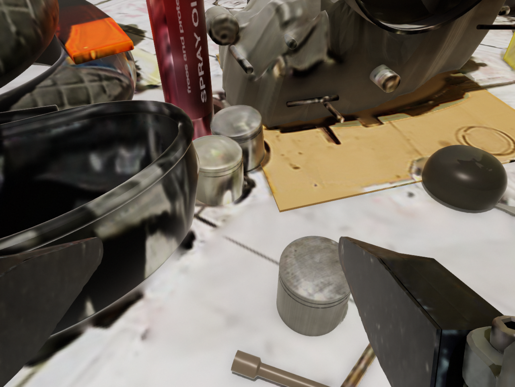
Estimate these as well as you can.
**How far does the hand need to go straight ahead to be even with the small piston at (231, 124)?
1: 27.7 cm
2: 56.8 cm**
1

**In the end effector frame, what up/down move lines me up with the spot at (279, 122)?
1: down: 3.1 cm
2: up: 3.1 cm**
2

**Sideways distance, fingertips to the grey piston at (307, 306)?
1: left: 4.5 cm
2: right: 4.5 cm**
2

**Along the line the hand is pointing, how far ahead of the fingertips does the dark grey dome at (470, 187) lie?
1: 23.0 cm
2: 7.5 cm
3: 13.1 cm
4: 40.4 cm**
1

**how far forward along the gripper's pointing direction is the grey piston at (307, 306) relative to the finger tips
1: 11.2 cm
2: 5.2 cm
3: 1.1 cm
4: 2.4 cm**
1

**Is the fingertip distance to the spot at (36, 0) shorter than 27 cm?
1: Yes
2: No**
2

